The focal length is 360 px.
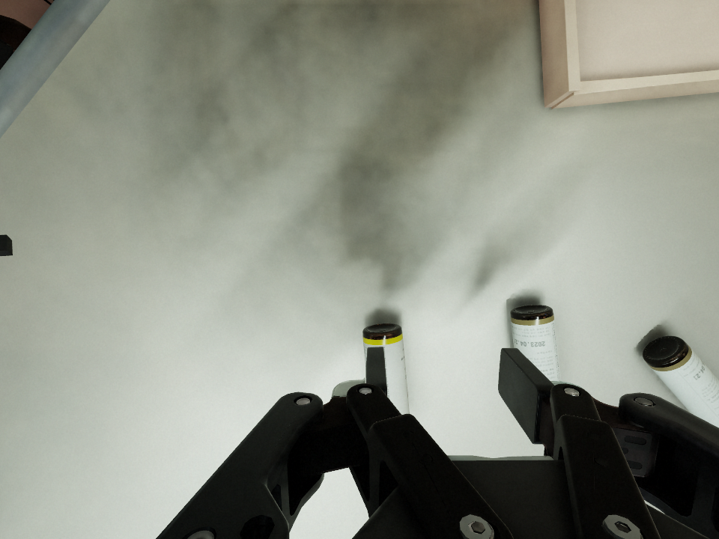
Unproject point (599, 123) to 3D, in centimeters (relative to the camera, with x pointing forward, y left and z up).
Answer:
(21.3, -14.5, 8.8)

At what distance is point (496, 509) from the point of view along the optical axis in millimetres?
72

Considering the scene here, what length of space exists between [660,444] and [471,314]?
0.403ft

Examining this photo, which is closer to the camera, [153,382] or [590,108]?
[590,108]

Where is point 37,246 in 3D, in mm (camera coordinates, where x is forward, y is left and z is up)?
(229, 194, 14)

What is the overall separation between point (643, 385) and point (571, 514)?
0.214m

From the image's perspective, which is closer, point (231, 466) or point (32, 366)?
point (231, 466)

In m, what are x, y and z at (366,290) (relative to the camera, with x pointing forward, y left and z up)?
(0.227, -0.005, -0.013)

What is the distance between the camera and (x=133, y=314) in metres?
0.232

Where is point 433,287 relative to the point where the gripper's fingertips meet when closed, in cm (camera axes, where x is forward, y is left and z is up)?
(6.2, -1.0, 3.2)

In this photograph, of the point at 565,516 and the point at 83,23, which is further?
the point at 83,23

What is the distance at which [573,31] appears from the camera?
182 mm

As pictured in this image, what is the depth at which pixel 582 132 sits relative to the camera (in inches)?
8.43

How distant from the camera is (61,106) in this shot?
220 millimetres

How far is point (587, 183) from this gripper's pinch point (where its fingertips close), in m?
0.150

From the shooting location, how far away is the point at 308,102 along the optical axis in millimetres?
216

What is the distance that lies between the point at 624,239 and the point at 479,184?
0.097 m

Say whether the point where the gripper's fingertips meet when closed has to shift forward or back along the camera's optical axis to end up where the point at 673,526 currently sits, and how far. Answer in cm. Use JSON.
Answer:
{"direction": "back", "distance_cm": 9.6}

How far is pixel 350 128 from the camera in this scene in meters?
0.217

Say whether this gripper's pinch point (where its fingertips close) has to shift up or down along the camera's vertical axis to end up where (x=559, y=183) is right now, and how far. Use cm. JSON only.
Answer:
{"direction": "up", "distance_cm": 9.6}

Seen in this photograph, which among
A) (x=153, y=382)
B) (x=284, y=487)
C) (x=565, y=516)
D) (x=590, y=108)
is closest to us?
(x=565, y=516)

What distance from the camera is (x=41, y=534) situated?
24.8 centimetres

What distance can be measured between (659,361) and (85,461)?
36.2 cm

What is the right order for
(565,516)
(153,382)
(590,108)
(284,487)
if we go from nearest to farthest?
1. (565,516)
2. (284,487)
3. (590,108)
4. (153,382)

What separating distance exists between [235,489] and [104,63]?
9.77 inches

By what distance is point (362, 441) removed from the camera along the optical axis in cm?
11.2

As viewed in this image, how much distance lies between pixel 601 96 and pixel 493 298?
0.417ft
